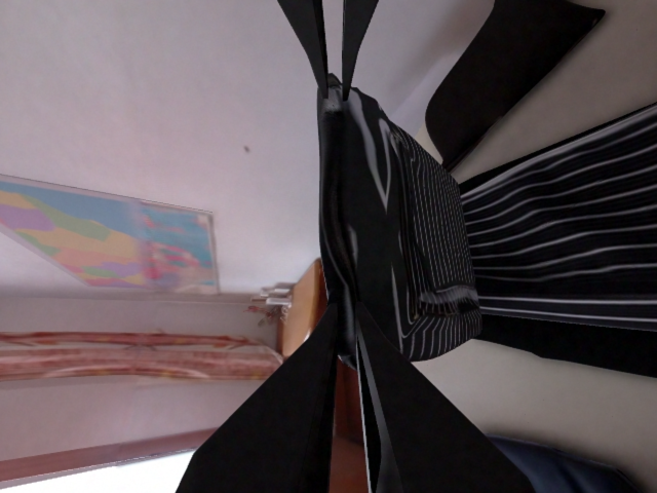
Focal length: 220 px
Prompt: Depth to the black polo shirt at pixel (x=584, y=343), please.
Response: 8.1 inches

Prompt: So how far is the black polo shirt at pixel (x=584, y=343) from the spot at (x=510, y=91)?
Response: 12.2 inches

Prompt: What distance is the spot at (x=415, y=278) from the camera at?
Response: 5.4 inches

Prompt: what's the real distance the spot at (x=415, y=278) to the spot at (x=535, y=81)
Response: 13.1 inches

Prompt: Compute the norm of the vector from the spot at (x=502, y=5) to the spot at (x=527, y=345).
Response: 18.5 inches

